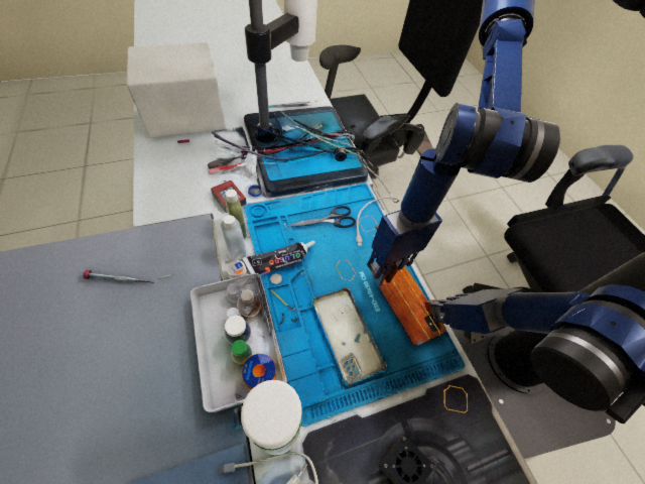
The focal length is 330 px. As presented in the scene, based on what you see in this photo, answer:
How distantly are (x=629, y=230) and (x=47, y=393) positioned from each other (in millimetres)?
1807

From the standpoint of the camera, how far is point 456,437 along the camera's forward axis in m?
0.52

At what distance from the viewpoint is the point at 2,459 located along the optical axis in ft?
1.52

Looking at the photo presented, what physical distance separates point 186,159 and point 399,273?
0.59 metres

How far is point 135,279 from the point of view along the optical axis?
627mm

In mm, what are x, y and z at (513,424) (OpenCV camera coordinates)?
(554, 527, 944)

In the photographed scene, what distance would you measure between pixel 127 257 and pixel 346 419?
0.52 meters

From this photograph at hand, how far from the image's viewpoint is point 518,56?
0.37 m

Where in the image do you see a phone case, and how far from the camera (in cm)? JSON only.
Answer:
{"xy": [356, 341], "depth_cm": 59.4}

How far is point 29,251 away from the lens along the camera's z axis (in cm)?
65.0

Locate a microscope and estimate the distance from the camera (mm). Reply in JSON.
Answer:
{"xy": [261, 34], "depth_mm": 646}

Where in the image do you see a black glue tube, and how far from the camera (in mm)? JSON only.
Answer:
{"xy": [262, 265], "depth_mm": 657}

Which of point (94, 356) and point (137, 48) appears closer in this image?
point (94, 356)

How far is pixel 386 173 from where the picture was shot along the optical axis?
6.731 ft

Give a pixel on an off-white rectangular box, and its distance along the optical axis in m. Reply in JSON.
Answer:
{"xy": [186, 84], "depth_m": 0.775}

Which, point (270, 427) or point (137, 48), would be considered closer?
point (270, 427)

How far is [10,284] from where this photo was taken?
608mm

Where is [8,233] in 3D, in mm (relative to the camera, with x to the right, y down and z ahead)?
(-1539, -42, 1597)

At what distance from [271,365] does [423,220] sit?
33.3cm

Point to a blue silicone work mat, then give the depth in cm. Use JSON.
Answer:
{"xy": [303, 366], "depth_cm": 55.8}

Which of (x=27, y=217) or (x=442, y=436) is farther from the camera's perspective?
(x=27, y=217)

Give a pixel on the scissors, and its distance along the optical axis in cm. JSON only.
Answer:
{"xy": [333, 215], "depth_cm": 75.2}

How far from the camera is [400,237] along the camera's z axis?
1.509 feet
